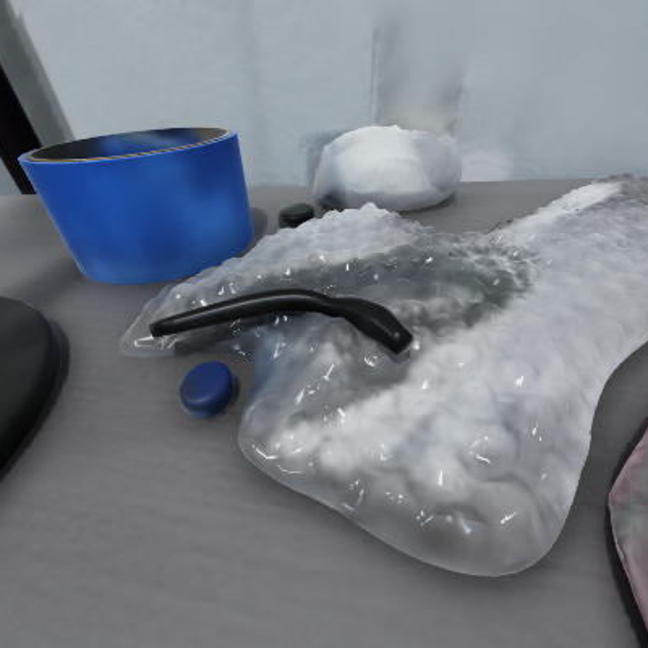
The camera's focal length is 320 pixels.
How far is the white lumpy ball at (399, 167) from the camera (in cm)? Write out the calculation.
Physical span ≈ 7.3 cm
Edge pixels: (319, 164), (461, 171)
Span in the image = √((461 − 319)² + (171 − 164)²) = 142 px
Distance = focal length × physical span / span in the image = 320 × 7.3 / 142 = 16.5 cm
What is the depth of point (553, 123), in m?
0.294
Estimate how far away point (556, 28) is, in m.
0.256
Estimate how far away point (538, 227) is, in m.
0.111
